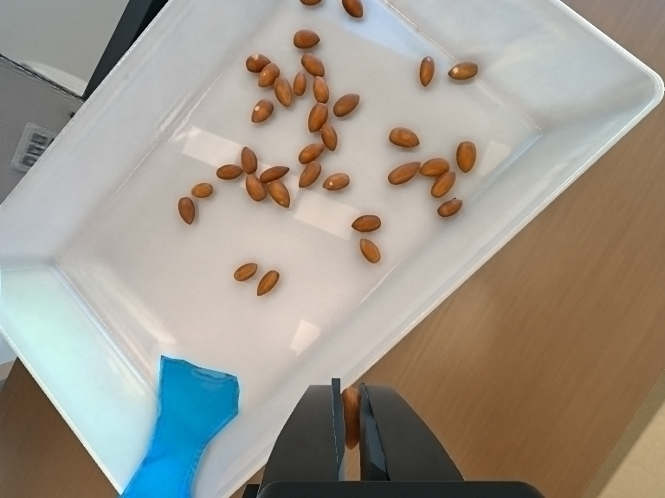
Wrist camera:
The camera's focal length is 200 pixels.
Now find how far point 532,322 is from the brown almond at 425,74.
around 185 millimeters
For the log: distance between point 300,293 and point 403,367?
around 93 millimeters
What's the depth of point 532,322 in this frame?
around 137 millimeters
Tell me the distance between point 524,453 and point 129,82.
around 369 millimeters
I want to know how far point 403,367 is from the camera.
around 146 millimeters
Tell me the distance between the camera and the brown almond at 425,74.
around 138 millimeters
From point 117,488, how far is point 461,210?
around 285 millimeters
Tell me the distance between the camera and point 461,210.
around 139 millimeters
